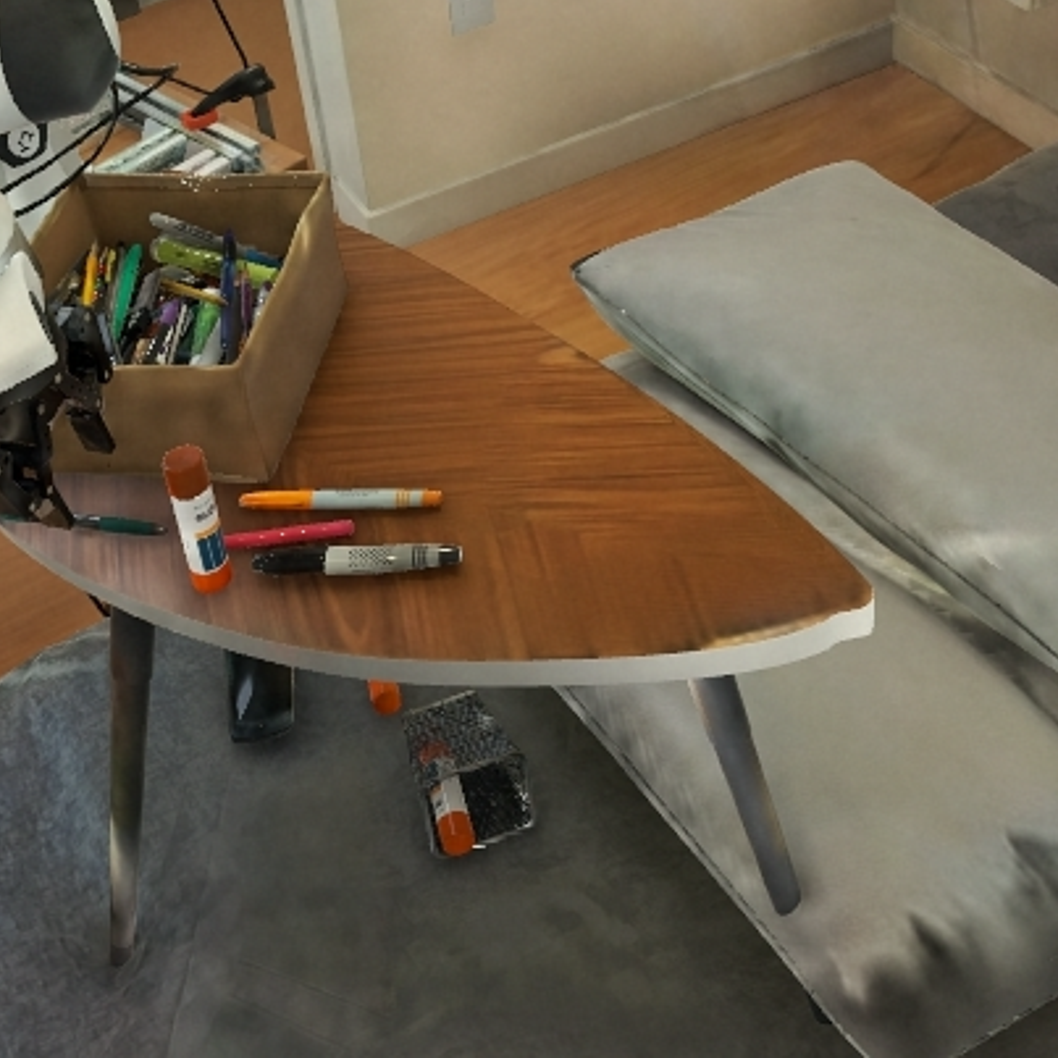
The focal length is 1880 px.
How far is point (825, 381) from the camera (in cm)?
163.7
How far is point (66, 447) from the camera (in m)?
1.303
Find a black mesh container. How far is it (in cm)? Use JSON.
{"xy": [450, 720], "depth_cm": 161.2}
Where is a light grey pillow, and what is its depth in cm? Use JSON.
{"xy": [1014, 500], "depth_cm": 151.9}
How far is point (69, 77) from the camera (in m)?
1.033
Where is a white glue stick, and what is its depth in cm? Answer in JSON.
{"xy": [198, 529], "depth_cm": 118.0}
